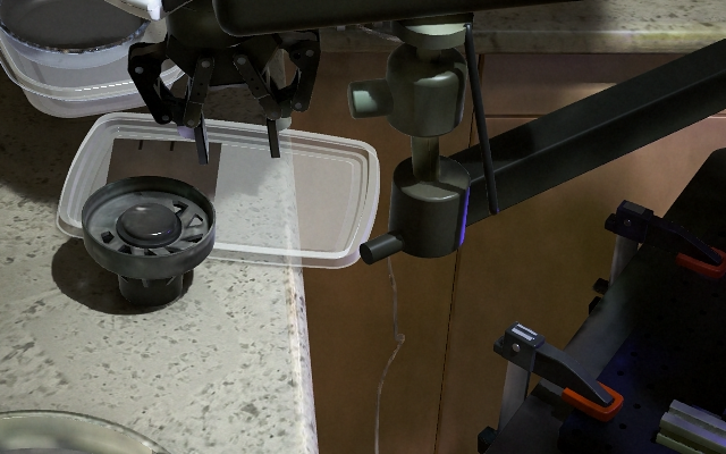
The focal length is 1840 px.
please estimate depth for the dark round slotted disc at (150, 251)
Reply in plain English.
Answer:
About 1.29 metres.
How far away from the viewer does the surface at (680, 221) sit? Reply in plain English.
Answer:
I'd estimate 1.58 metres.
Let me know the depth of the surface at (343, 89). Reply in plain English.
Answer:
1.69 metres from the camera.
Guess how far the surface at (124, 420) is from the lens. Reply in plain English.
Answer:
1.23 metres from the camera.
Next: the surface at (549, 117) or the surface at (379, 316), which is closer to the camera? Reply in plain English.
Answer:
The surface at (549, 117).
